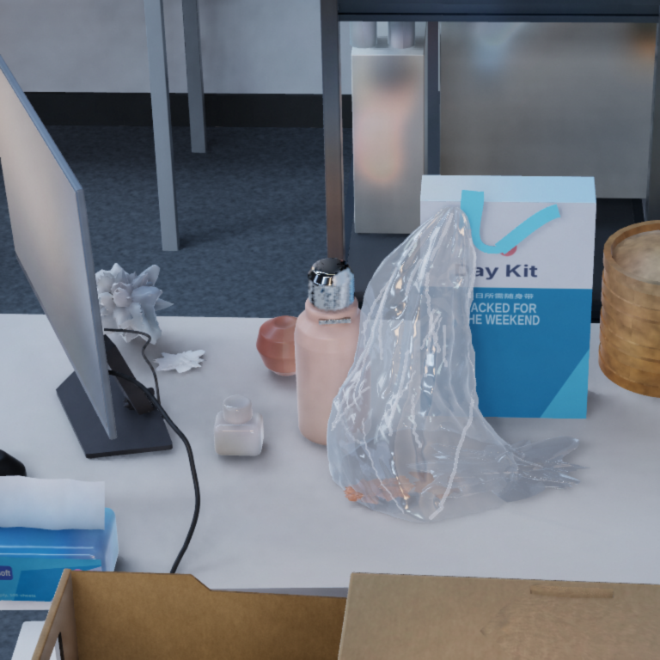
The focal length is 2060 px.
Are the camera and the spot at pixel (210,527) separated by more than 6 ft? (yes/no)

yes

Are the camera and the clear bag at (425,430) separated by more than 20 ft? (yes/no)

no

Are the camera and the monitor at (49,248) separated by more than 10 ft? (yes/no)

no

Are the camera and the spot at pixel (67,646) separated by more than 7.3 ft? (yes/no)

no

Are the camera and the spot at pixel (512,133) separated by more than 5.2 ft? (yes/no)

yes

